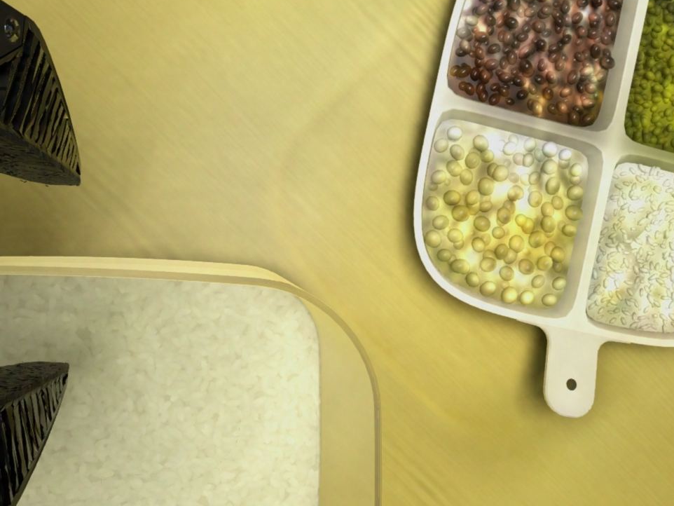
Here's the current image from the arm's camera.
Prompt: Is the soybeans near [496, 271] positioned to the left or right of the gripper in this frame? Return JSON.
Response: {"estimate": "right"}

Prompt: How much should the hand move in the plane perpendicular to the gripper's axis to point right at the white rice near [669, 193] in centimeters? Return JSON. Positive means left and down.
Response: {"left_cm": -20.8, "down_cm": -3.8}

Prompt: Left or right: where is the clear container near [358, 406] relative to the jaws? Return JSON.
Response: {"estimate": "right"}

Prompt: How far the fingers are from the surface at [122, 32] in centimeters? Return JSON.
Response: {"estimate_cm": 13.2}

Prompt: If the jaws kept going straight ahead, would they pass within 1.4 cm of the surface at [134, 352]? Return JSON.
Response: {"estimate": false}

